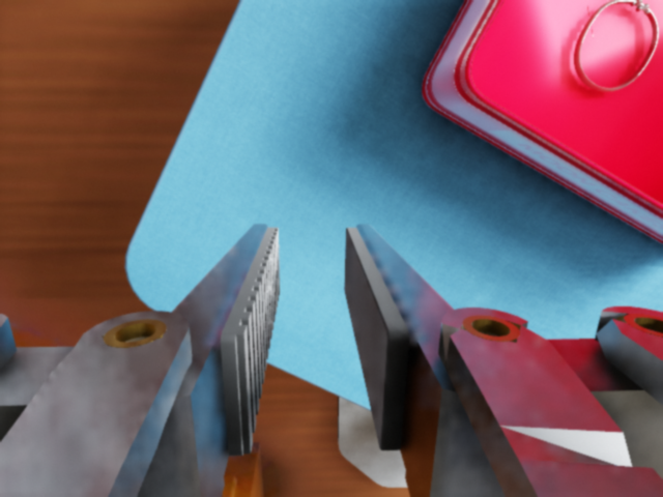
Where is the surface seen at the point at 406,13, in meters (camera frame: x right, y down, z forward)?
(0.043, -0.134, 0.222)

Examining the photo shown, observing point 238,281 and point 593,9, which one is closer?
point 238,281

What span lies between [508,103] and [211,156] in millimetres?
185

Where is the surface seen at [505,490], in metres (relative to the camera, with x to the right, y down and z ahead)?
(0.012, 0.017, 0.028)

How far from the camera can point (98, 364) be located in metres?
0.035

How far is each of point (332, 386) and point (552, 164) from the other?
20.8 cm

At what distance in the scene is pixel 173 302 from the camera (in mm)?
265

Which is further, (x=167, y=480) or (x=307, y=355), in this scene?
(x=307, y=355)

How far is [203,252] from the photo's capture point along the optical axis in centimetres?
25.6

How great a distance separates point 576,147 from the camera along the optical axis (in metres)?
0.247

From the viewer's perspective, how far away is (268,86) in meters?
0.229

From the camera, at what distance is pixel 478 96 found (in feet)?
0.557

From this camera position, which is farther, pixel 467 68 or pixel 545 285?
pixel 545 285

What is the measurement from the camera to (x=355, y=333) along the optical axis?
0.089 meters

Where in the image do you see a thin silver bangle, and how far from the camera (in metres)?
(577, 54), 0.226 metres

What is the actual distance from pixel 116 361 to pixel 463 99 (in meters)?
0.194

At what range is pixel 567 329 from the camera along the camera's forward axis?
28.6 cm

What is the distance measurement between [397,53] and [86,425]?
0.243m
